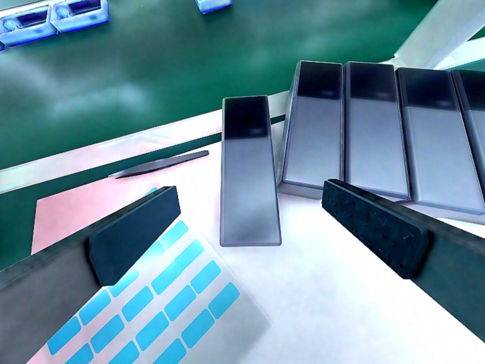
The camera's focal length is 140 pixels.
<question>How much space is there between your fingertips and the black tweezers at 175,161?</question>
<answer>0.136 m</answer>
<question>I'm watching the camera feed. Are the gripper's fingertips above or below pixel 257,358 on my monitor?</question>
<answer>above</answer>
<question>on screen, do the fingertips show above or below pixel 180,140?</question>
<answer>below</answer>
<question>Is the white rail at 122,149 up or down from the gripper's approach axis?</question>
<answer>up</answer>
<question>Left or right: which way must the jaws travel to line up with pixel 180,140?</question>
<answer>left</answer>
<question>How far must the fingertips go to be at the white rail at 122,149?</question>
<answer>0.218 m</answer>
